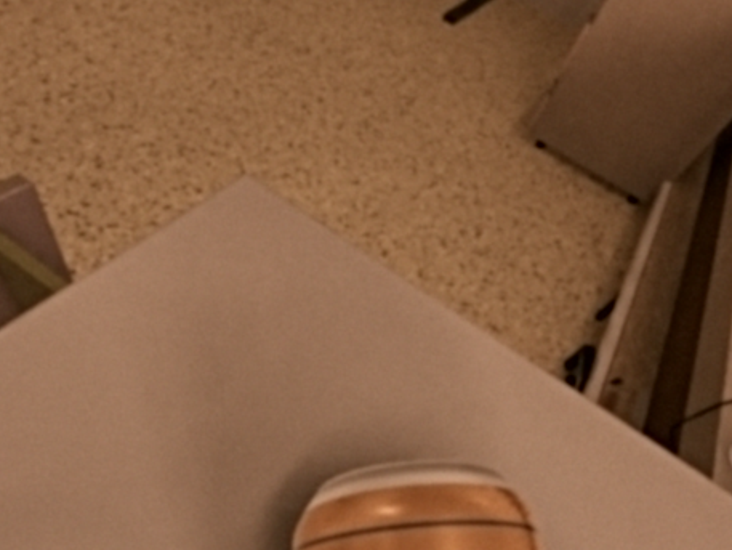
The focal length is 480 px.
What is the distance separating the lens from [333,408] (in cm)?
17.8

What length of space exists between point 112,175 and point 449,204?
1.046 metres

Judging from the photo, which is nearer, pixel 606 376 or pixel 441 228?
pixel 606 376

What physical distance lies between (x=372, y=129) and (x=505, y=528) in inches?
73.59

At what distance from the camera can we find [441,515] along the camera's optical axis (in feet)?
0.321

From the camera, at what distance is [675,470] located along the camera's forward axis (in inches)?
7.68

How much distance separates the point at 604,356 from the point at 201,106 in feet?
4.886

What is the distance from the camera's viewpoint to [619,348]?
47.75 inches

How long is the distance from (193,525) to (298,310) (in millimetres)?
91

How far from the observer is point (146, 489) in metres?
0.146

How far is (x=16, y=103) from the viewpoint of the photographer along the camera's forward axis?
4.945 ft

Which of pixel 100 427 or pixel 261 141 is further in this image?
pixel 261 141

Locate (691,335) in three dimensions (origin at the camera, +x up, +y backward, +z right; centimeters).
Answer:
(-15.4, -115.3, 80.5)

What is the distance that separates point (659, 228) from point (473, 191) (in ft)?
2.080

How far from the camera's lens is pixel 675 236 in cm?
160.4

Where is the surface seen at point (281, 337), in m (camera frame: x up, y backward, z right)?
(-0.026, -0.193, -0.034)

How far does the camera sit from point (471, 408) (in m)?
0.192

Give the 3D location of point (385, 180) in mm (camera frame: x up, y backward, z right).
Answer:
(316, -1697, 70)

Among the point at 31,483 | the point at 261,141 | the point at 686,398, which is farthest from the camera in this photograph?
the point at 261,141

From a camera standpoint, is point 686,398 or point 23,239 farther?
point 686,398

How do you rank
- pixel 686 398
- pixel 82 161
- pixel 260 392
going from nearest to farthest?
pixel 260 392 → pixel 686 398 → pixel 82 161

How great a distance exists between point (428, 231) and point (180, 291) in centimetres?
142.2

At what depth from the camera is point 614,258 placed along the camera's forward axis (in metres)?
1.730
